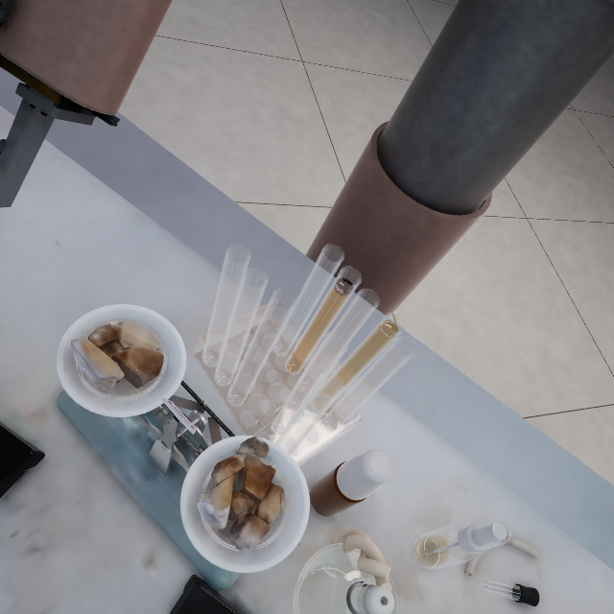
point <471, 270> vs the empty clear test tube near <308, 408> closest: The empty clear test tube near <308, 408>
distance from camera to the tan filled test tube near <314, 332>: 42.8 cm
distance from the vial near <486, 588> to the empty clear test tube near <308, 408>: 25.7 cm
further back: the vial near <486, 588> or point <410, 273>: Point <410, 273>
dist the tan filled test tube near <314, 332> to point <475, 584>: 26.4 cm
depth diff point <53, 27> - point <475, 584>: -18.4 cm
